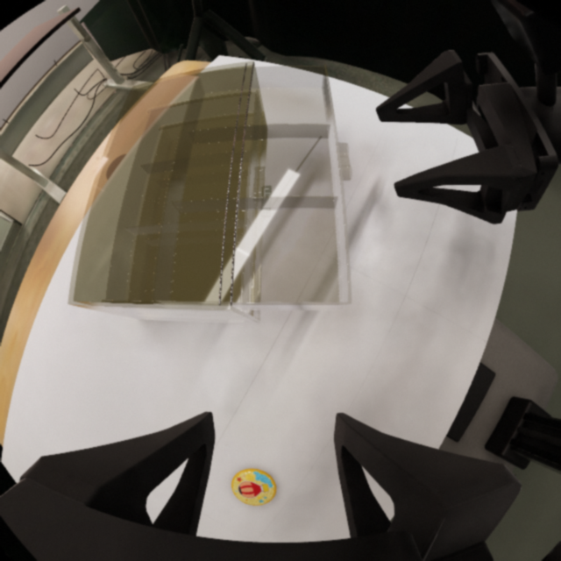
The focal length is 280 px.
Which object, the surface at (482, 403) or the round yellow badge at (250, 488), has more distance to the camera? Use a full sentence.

Between the surface at (482, 403) and the round yellow badge at (250, 488), the object deeper in the scene is the surface at (482, 403).

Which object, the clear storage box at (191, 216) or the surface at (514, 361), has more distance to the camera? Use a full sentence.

Between the clear storage box at (191, 216) and the surface at (514, 361), the object deeper in the scene is the surface at (514, 361).

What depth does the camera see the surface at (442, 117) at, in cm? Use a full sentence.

The surface at (442, 117) has a depth from the camera of 17.3cm.

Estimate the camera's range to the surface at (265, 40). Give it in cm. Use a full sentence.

The surface at (265, 40) lies at roughly 110.1cm from the camera.

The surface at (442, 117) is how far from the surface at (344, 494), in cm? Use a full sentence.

The direct distance between the surface at (344, 494) and the surface at (442, 117) works out to 25.0cm.

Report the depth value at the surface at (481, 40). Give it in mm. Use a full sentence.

From the lens, the surface at (481, 40) is about 581mm away.

